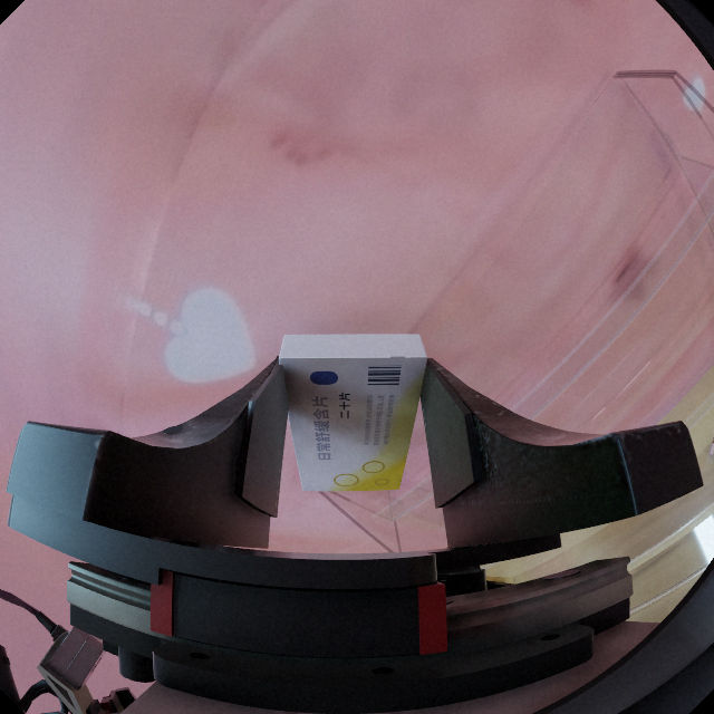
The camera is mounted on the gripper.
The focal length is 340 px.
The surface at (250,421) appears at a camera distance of 9.1 centimeters.
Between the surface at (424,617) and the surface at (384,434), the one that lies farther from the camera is the surface at (384,434).
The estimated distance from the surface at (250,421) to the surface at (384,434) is 8.4 centimeters.
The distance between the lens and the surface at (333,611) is 2.6 centimeters.
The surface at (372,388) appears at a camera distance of 14.1 centimeters.
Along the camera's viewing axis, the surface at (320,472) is 17.9 centimeters out.
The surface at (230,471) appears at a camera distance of 7.8 centimeters.
